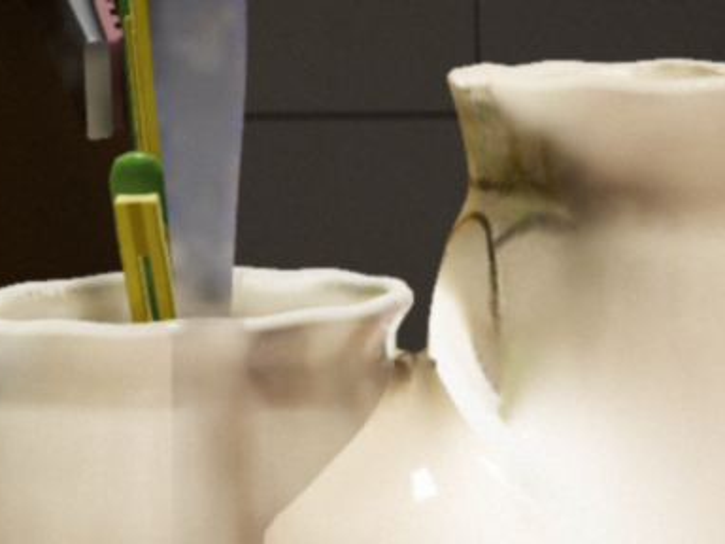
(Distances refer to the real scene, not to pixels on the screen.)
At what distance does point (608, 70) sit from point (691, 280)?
3.29 inches

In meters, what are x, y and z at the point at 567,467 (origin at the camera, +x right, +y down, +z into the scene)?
(0.033, 0.031, 0.387)

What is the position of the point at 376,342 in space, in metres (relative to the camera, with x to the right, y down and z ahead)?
(0.002, 0.012, 0.407)

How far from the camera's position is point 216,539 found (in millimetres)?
383

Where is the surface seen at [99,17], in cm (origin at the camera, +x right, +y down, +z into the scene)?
(-4.5, -4.3, 41.1)

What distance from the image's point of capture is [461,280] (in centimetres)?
40.7

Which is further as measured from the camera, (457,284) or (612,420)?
(457,284)

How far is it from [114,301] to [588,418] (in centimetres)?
10.7

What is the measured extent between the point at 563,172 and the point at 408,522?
0.061m

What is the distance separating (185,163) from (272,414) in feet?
0.147

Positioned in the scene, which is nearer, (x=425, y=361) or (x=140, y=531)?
(x=140, y=531)

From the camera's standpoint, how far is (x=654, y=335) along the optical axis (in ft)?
1.246

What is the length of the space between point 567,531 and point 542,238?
0.155 ft

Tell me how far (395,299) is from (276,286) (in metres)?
0.050

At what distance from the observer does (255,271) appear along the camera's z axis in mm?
456

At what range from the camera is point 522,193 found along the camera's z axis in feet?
1.305

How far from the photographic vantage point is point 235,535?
1.260ft

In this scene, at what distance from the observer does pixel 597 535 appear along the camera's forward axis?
386 millimetres

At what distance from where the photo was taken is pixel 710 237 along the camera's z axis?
38.0 cm

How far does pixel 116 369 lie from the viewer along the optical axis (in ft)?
1.266
